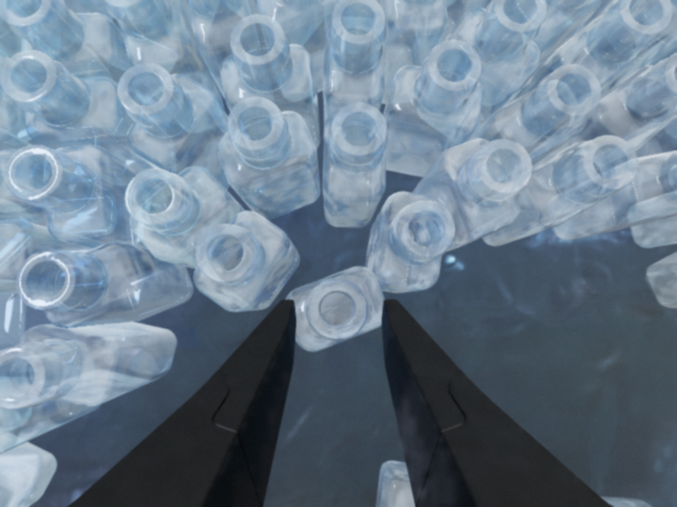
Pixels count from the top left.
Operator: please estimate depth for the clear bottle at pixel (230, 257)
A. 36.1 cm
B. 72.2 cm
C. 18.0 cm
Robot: C
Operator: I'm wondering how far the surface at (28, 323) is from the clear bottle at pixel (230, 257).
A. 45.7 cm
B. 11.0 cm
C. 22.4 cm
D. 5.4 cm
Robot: B
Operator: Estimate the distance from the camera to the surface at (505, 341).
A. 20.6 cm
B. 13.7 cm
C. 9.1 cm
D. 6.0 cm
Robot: A
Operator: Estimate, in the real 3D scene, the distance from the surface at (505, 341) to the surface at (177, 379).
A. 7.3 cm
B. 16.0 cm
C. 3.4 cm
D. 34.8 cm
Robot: B
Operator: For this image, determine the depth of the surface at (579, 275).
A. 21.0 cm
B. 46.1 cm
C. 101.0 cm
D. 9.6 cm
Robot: A
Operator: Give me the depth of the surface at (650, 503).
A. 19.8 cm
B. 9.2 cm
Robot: A
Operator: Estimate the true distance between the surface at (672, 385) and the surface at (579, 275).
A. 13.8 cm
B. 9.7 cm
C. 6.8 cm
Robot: C
